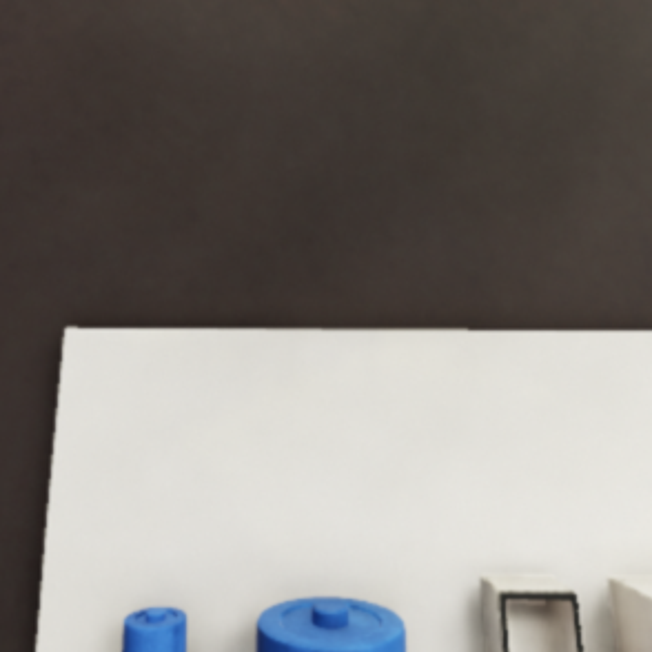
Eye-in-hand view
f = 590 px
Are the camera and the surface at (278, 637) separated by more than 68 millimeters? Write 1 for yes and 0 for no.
1
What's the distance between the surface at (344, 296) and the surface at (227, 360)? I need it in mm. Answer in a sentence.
It comes to 39 millimeters.
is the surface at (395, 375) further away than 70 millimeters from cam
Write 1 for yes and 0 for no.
1
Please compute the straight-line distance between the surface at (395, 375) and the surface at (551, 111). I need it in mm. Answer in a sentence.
It's about 97 millimeters.
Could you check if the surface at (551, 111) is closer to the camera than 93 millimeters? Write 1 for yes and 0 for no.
0
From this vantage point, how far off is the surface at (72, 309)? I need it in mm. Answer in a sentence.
It's roughly 165 millimeters from the lens.
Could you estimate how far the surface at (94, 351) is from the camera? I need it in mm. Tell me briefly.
Somewhere near 157 millimeters.
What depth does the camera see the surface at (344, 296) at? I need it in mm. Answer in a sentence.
It's roughly 171 millimeters from the lens.
